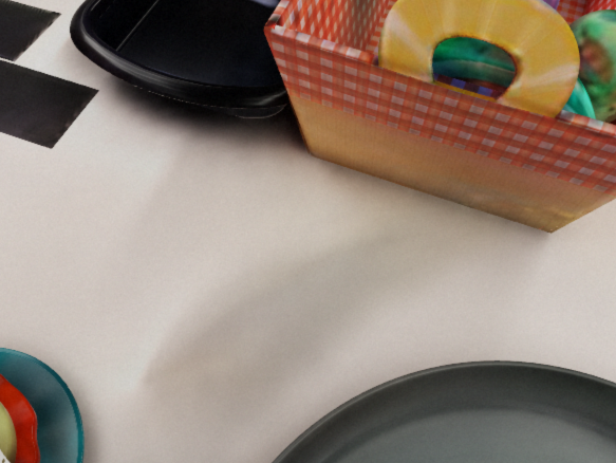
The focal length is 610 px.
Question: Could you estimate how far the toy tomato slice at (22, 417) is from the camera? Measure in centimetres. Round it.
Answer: 25

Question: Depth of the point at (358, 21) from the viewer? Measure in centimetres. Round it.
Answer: 37

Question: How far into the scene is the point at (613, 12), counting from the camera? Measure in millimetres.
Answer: 280

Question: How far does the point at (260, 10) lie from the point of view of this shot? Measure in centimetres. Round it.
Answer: 42

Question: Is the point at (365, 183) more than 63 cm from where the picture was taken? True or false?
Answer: false

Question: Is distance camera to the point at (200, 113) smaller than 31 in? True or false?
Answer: true

